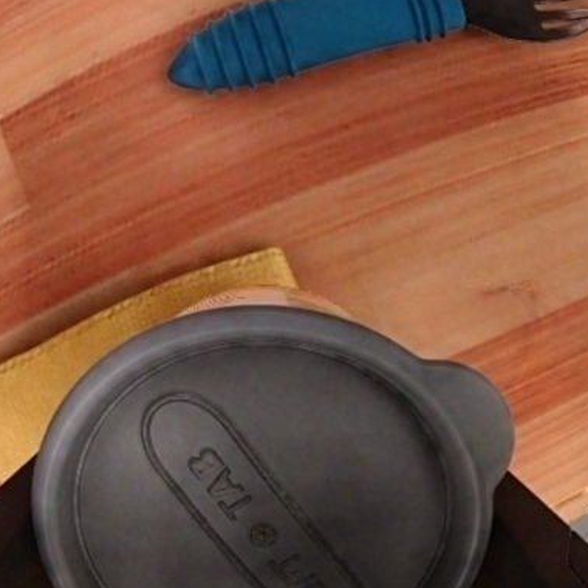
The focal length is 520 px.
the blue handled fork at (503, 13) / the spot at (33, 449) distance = 19.4 centimetres
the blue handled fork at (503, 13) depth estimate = 13.7 centimetres
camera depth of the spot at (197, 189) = 14.1 centimetres
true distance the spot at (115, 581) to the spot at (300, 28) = 12.8 centimetres
